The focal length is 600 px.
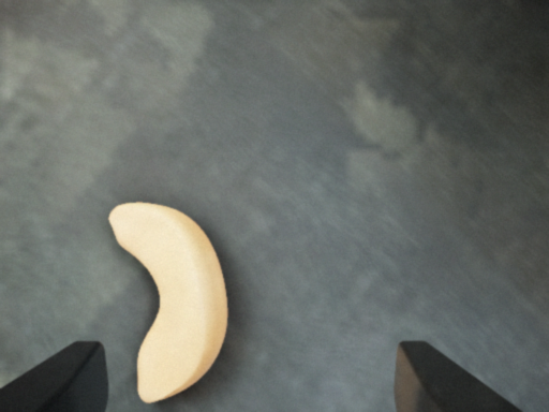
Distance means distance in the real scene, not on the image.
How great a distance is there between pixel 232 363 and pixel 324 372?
2.9 cm

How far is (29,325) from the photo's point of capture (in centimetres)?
18.8

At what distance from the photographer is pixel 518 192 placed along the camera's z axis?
0.647 feet

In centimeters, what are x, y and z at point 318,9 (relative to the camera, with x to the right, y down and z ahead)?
(1.5, -6.7, 20.3)

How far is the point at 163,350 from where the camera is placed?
175 millimetres

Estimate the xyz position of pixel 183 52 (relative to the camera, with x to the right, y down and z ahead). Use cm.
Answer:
(-3.0, -5.1, 20.0)

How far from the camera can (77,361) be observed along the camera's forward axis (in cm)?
8.3

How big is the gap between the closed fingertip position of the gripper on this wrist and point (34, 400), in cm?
3.4

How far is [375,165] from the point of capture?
0.197 meters

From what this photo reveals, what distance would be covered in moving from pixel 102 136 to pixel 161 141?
0.063 ft

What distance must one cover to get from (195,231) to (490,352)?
101 mm

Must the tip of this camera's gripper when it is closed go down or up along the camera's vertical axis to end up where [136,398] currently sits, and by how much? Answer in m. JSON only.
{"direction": "down", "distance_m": 0.034}

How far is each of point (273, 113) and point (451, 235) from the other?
0.070m

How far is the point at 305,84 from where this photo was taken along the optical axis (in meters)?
0.200

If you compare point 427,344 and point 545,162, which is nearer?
point 427,344

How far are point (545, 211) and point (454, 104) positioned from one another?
46mm

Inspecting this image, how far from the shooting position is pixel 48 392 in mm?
74

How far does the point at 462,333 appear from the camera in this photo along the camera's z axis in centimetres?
19.1

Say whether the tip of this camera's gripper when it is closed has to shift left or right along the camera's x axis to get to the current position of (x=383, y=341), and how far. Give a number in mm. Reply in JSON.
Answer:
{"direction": "right", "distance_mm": 38}

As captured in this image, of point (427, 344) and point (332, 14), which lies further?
point (332, 14)

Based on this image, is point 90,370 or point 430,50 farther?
point 430,50

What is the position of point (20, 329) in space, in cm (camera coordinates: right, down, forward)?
(-7.9, 3.9, 18.7)

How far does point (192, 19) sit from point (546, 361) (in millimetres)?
160

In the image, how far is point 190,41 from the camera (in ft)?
0.658

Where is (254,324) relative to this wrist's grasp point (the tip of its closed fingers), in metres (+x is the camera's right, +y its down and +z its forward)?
(-0.003, 0.012, 0.095)
